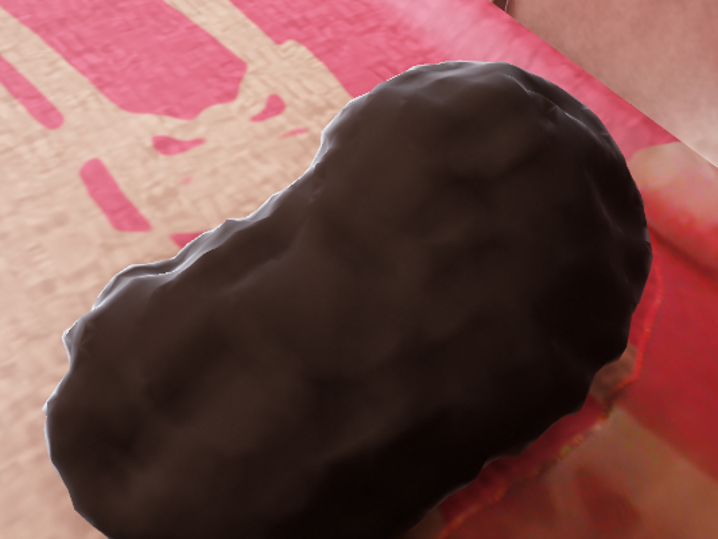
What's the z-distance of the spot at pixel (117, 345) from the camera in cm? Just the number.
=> 28.9
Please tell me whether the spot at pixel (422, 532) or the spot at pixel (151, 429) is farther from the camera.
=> spot at pixel (422, 532)
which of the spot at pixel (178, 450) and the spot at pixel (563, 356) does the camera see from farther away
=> spot at pixel (563, 356)
